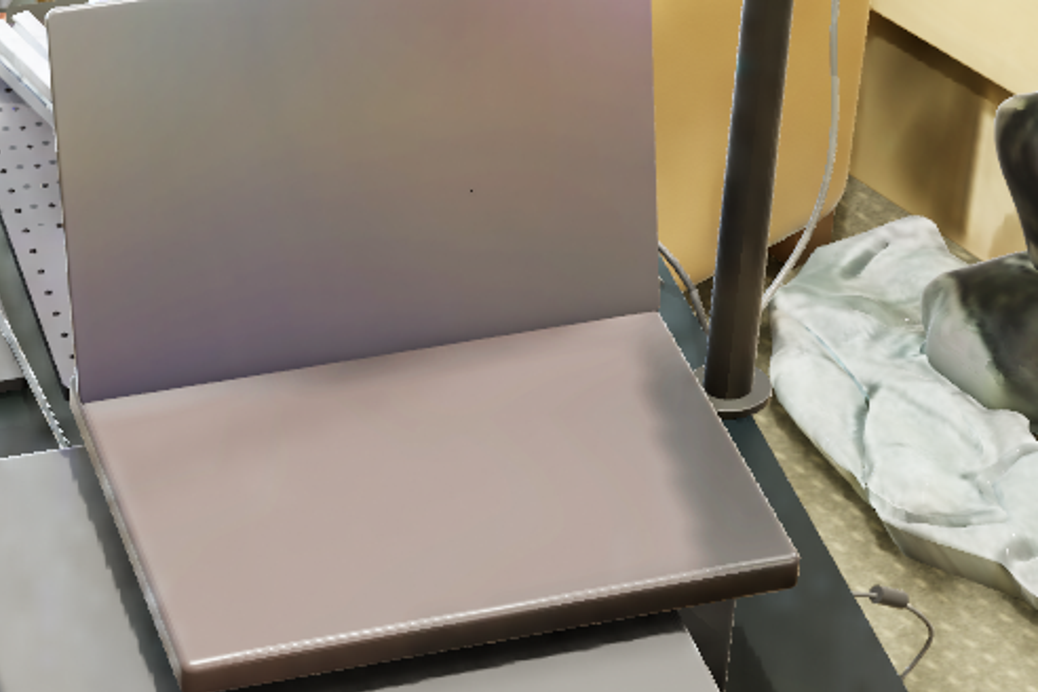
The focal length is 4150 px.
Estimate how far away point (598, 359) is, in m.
2.74
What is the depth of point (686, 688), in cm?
255.3
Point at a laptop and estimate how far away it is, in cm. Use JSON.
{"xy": [431, 239], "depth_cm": 271.3}
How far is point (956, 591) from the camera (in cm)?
389.4
